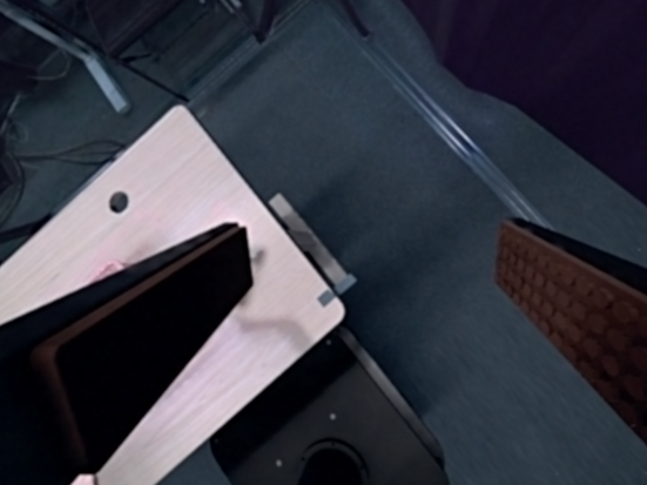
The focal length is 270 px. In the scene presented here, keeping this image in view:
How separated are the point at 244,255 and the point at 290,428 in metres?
0.891

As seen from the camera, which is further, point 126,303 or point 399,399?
point 399,399

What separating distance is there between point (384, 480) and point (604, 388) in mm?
928

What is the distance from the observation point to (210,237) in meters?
0.076

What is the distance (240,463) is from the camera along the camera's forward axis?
879 millimetres

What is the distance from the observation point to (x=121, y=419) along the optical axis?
0.164 feet

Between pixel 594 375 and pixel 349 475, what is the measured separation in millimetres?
863

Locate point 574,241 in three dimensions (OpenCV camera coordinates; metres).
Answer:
(0.057, -0.001, 0.053)

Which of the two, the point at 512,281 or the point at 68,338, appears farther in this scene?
the point at 512,281

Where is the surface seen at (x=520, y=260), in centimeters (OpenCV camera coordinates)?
(5.1, 0.4, 6.3)

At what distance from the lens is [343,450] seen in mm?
779

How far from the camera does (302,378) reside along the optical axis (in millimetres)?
824

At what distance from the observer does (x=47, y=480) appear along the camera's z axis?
0.044 m

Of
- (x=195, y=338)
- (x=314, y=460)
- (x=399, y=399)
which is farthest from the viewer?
(x=399, y=399)

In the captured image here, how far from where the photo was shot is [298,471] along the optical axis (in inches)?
32.11

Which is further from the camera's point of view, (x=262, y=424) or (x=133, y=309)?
(x=262, y=424)

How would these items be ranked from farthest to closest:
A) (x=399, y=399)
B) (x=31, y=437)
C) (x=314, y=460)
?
1. (x=399, y=399)
2. (x=314, y=460)
3. (x=31, y=437)

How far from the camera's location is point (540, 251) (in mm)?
56

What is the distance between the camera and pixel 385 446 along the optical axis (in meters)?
0.758

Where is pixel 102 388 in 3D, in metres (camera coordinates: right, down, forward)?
(-0.029, 0.019, 0.047)

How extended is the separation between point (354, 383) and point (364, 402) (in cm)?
5.3

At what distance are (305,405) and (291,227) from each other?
650 mm
